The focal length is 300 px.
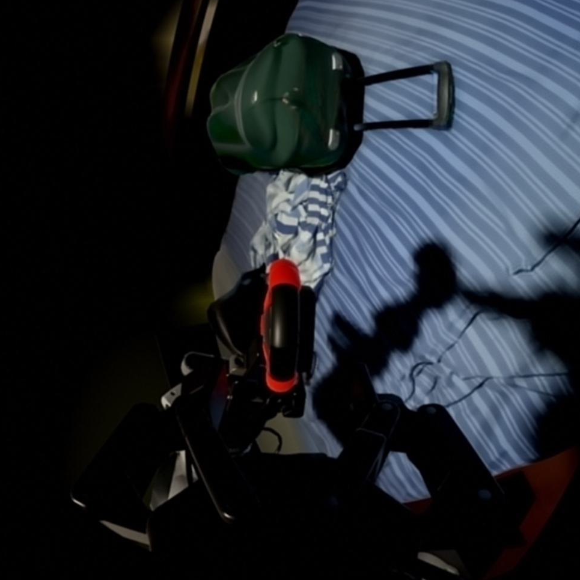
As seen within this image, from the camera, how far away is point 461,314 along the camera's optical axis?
438 mm

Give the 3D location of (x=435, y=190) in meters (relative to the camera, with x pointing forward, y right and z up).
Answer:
(0.451, 0.243, 0.168)

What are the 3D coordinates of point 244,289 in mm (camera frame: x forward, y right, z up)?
(917, -139, 2)

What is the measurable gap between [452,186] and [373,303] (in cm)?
29.5

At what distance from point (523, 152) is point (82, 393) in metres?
1.855

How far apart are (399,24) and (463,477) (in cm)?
68.1

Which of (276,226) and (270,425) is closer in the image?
(276,226)

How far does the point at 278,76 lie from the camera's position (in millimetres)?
462

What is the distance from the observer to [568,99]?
8.53 inches

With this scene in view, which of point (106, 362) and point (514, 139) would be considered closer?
point (514, 139)

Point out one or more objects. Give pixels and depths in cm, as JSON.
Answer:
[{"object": "green trolley bag", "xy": [300, 110], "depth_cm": 50.4}]

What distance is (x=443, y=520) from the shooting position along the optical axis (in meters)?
0.068

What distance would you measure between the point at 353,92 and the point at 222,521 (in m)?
0.674

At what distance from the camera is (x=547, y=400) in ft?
1.034

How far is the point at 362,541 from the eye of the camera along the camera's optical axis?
0.061 meters

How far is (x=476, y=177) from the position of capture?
0.378 meters

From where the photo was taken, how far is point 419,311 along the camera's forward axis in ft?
1.750

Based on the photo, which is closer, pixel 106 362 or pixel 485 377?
pixel 485 377
